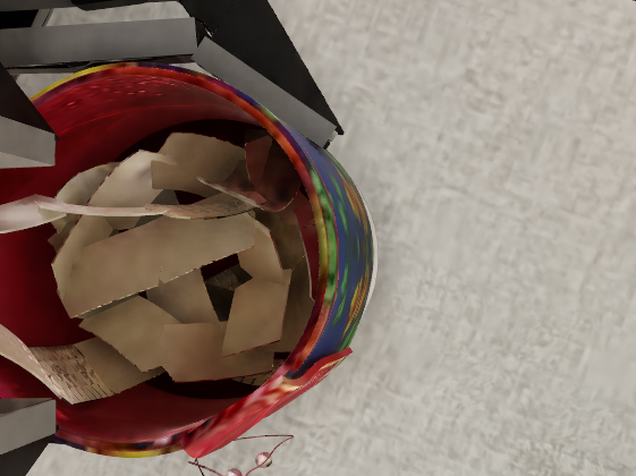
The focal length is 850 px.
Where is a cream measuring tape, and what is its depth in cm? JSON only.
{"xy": [177, 308], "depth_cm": 21.1}
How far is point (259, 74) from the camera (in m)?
0.193
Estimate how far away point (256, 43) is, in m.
0.193
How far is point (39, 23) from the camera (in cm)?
21.7
